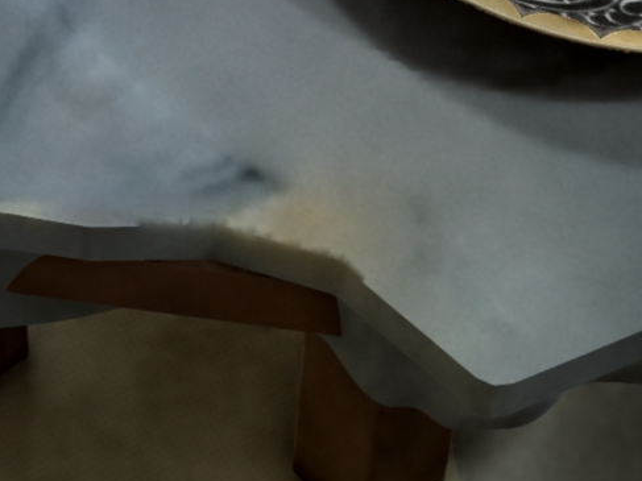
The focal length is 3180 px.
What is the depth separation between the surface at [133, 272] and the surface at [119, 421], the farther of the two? It's 18.2 cm deeper.
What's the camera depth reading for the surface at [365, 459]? 111.2 cm.
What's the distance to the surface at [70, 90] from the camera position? Around 99.3 cm.
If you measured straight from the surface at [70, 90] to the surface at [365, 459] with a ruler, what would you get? 19.5 cm
